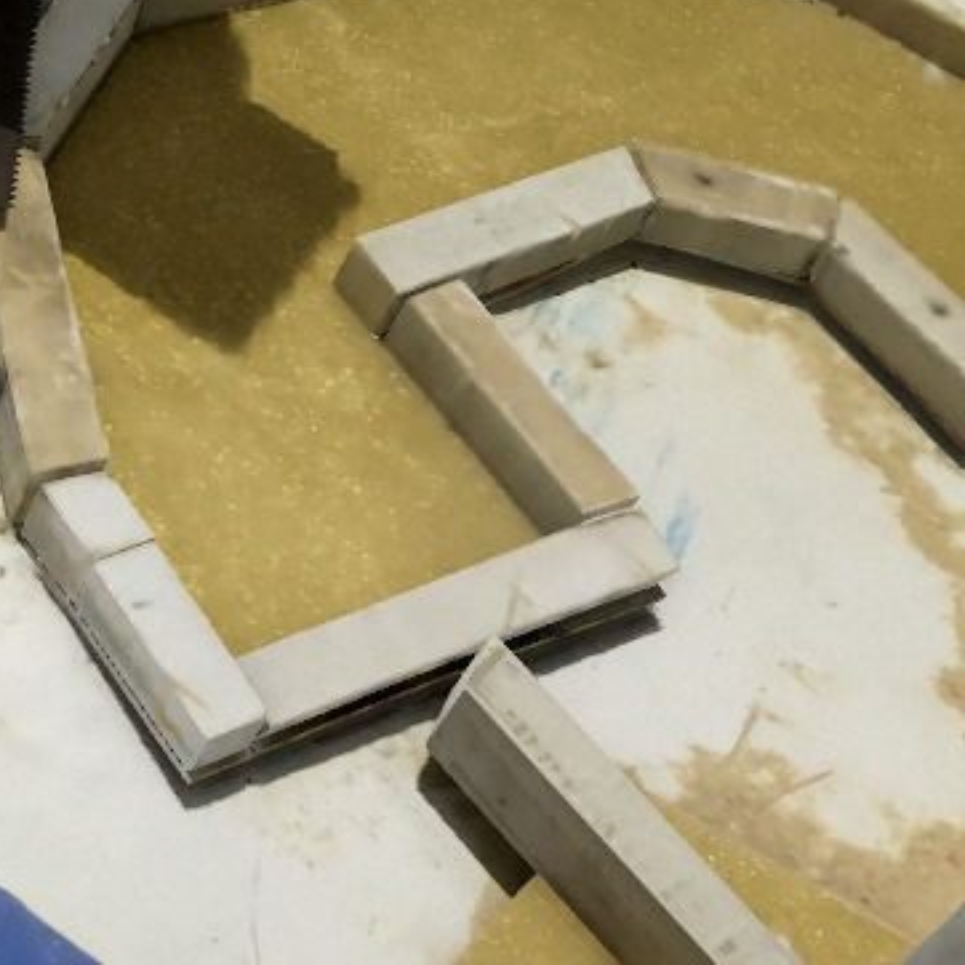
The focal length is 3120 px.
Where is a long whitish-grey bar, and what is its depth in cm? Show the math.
Pixel: (590, 854)
Endpoints: (549, 886), (646, 797)
Span in the image = √((646 − 549)² + (886 − 797)²) = 132 px
Physical span ≈ 4.1 cm
Depth = focal length × physical span / span in the image = 3120 × 4.1 / 132 = 96.9 cm
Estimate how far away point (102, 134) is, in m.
1.12
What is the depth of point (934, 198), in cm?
123.0
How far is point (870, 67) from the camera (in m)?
1.27
